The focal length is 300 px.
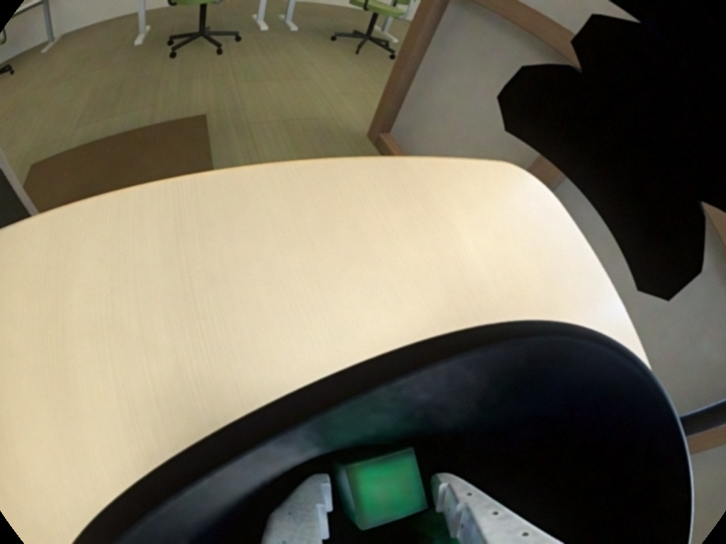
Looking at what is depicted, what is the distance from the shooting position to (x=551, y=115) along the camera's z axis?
1.4 cm

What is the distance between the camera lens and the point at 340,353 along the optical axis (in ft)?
0.362

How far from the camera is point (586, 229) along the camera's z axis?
69.3 centimetres

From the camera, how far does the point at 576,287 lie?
17.7 cm

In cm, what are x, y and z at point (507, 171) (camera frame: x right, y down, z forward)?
(12.3, -8.6, 22.5)

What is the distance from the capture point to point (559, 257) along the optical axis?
0.187m

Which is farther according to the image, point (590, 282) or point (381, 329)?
point (590, 282)

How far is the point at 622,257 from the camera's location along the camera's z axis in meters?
0.607

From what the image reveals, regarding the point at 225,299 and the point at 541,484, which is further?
the point at 225,299

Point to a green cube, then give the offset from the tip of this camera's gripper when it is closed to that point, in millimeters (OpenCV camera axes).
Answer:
(380, 496), offset (0, -3, -10)

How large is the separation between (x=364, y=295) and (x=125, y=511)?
0.115 metres

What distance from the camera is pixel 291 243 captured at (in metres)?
0.128

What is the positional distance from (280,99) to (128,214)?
1.674 meters

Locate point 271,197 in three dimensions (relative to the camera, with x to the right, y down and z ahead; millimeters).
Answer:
(-44, -36, 138)

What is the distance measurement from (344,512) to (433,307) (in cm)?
9.3

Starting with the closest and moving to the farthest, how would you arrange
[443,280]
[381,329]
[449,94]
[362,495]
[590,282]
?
[362,495] < [381,329] < [443,280] < [590,282] < [449,94]

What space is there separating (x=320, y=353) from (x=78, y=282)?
0.111 metres

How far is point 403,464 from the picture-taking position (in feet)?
0.230
